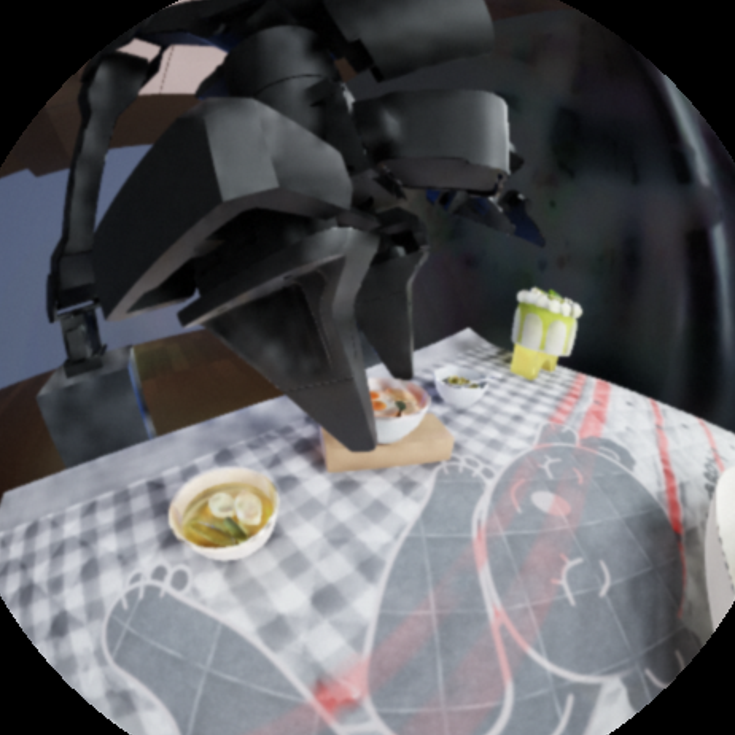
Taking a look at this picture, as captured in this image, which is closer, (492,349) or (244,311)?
(244,311)

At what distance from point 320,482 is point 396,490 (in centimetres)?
3.6

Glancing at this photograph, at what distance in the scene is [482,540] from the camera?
96 millimetres

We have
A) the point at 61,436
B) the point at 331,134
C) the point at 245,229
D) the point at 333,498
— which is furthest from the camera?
the point at 61,436

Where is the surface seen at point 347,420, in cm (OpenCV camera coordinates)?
(-0.7, 1.8, 9.9)

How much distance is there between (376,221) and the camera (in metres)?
0.122

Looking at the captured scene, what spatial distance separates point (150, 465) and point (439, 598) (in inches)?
6.14

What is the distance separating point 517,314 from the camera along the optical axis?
259 mm

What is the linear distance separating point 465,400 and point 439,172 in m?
0.141

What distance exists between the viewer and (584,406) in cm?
20.1

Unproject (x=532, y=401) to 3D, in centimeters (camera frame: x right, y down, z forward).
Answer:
(13.3, 2.6, 21.0)

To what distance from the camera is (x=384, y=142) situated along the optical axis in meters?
0.080

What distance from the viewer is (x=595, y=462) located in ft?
0.438

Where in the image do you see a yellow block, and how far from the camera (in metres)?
(521, 361), 0.260 metres

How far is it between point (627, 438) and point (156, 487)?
30.1 centimetres

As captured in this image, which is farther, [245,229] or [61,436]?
[61,436]

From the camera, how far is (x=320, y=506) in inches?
4.51

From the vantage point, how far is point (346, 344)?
3.24 inches
